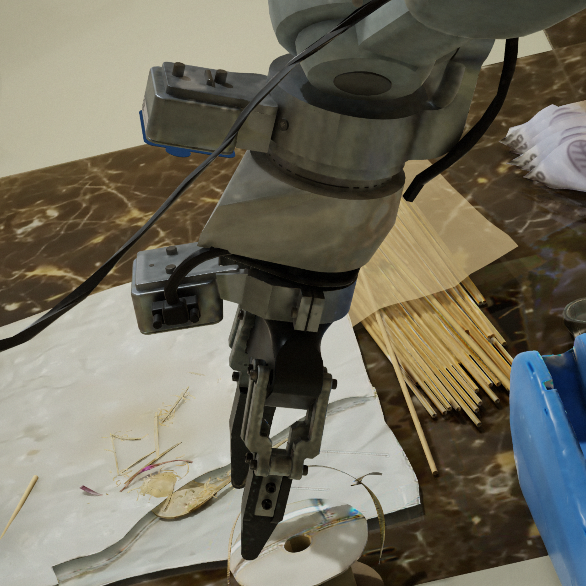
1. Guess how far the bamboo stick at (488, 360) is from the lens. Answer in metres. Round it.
Roughly 1.3 m from the viewpoint.
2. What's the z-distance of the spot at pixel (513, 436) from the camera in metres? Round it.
Depth: 1.2 m.
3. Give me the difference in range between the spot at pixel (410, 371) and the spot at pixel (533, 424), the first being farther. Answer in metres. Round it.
Roughly 0.2 m farther from the camera.
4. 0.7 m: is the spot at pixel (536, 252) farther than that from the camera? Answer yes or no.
yes
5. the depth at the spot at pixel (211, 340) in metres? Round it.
Somewhere near 1.4 m.
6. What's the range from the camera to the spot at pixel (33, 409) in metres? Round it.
1.4 m from the camera.
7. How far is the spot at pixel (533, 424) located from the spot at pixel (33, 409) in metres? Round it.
Roughly 0.4 m in a straight line.
